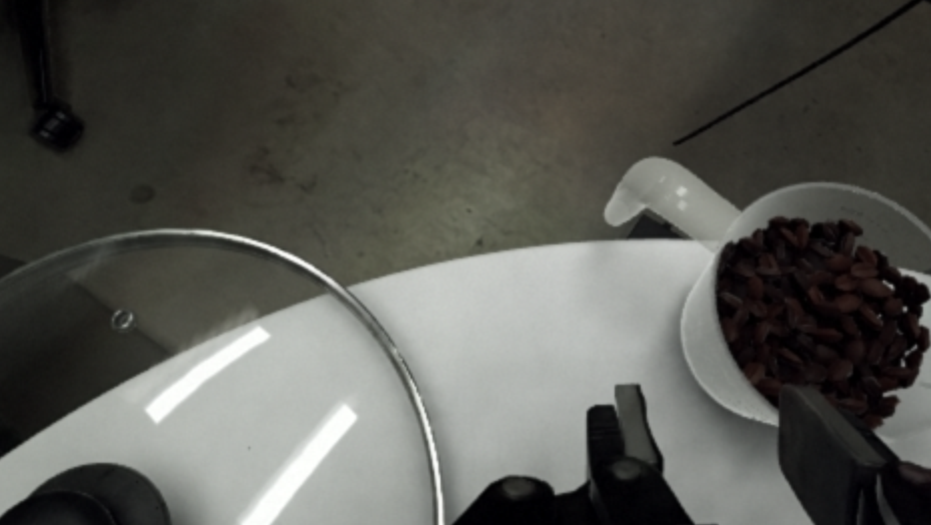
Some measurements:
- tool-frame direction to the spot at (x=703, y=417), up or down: down
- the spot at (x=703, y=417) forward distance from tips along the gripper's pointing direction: 113 millimetres
